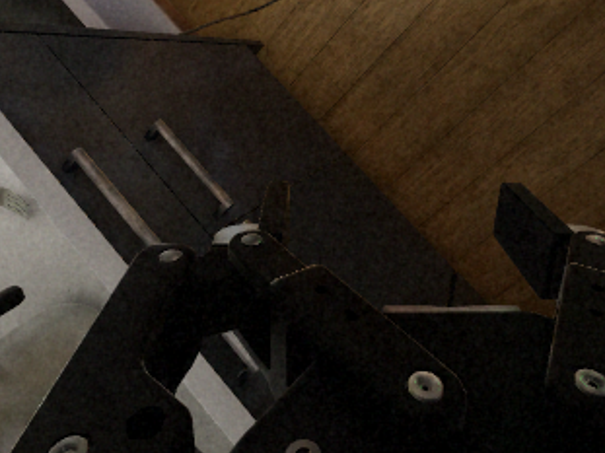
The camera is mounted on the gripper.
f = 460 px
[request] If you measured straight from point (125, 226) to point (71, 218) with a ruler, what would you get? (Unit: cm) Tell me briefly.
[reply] The estimated distance from point (71, 218) to point (125, 226) is 7.8 cm.
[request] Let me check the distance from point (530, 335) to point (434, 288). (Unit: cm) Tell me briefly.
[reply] From point (530, 335) to point (434, 288) it is 98.7 cm.
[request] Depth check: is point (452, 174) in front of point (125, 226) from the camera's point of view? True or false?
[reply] False
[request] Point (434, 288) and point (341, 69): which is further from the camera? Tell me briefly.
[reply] Comparing point (434, 288) with point (341, 69), the object at greater depth is point (341, 69).
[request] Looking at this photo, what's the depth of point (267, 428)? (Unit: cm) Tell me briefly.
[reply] From the lens, point (267, 428) is about 7.5 cm away.
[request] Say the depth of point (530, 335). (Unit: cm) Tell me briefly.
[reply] From where the picture was taken, point (530, 335) is about 9.1 cm away.
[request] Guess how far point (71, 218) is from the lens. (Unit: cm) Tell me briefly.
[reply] The z-distance from the camera to point (71, 218) is 51.0 cm.
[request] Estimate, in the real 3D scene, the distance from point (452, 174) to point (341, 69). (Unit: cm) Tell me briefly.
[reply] Measured in 3D, the distance from point (452, 174) to point (341, 69) is 41.9 cm.
